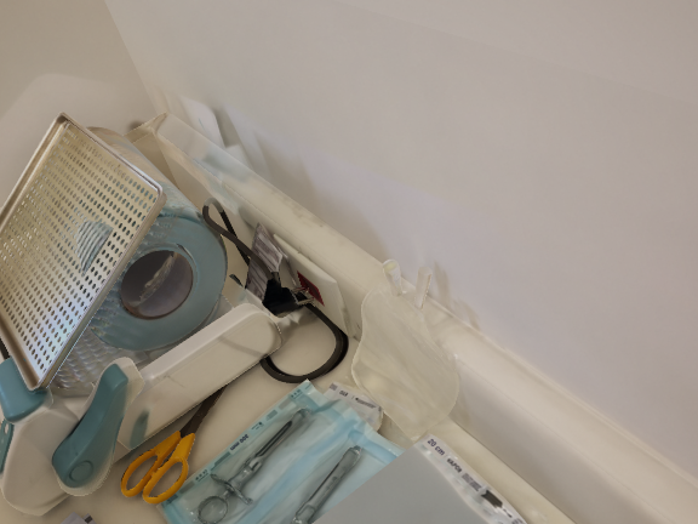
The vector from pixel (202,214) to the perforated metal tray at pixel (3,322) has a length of 242mm.
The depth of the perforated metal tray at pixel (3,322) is 799mm.
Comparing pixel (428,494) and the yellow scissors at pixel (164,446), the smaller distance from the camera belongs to pixel (428,494).
